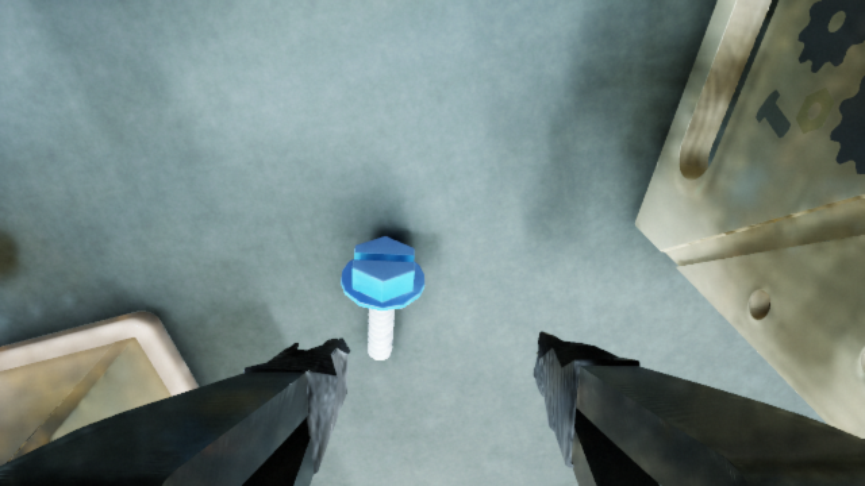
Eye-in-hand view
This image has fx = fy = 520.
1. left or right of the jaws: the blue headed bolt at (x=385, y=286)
Left.
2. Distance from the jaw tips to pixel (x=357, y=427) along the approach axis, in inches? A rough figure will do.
4 inches.
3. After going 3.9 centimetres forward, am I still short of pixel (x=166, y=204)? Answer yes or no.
Yes.
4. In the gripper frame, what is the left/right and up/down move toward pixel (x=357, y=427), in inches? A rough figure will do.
2 inches left, then 4 inches down.
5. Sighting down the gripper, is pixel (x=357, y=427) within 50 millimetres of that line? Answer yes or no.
No.
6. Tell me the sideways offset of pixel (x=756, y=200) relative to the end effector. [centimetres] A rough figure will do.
9 centimetres right.
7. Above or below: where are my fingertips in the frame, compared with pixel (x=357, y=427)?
Above.
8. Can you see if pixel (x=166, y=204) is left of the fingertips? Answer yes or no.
Yes.
